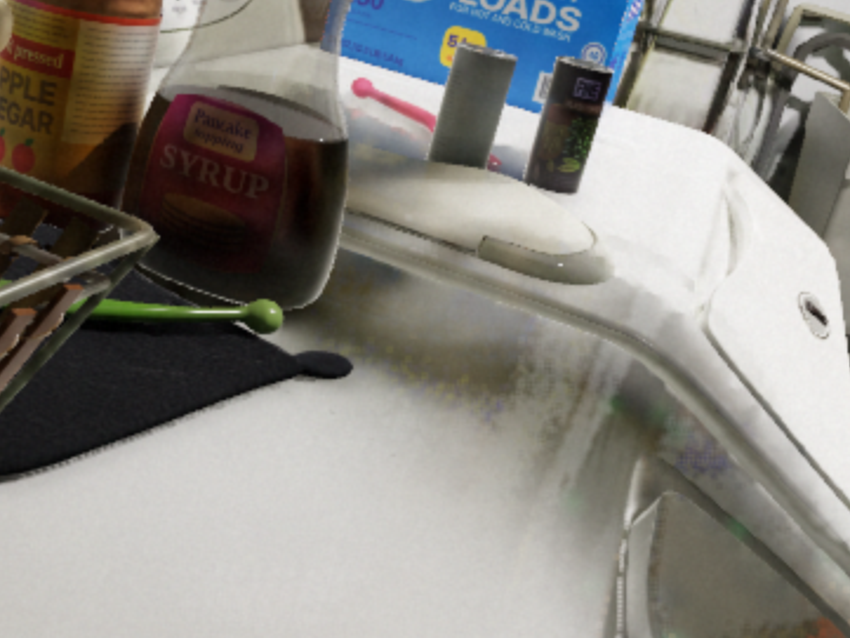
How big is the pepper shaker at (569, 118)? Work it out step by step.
Real span ~ 9.7 cm
Opposite edges: (549, 190), (586, 60)
Span in pixels = sqrt((586 - 549)**2 + (190 - 60)**2) = 135 px
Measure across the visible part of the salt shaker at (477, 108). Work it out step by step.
Real span ~ 4.0 cm
Opposite edges: (443, 99), (501, 115)
Span in pixels = sqrt((501 - 443)**2 + (115 - 99)**2) = 60 px
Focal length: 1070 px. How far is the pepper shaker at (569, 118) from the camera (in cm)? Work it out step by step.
Depth = focal length * real span / span in pixels = 1070 * 9.7 / 135 = 76.9 cm
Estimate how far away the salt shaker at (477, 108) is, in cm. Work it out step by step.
Depth = focal length * real span / span in pixels = 1070 * 4.0 / 60 = 71.3 cm
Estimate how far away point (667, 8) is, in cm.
230.9
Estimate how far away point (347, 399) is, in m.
0.40
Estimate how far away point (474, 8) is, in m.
1.02
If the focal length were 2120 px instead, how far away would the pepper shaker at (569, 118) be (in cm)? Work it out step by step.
Depth = focal length * real span / span in pixels = 2120 * 9.7 / 135 = 152.3 cm
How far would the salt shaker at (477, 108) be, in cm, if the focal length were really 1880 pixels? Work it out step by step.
Depth = focal length * real span / span in pixels = 1880 * 4.0 / 60 = 125.3 cm
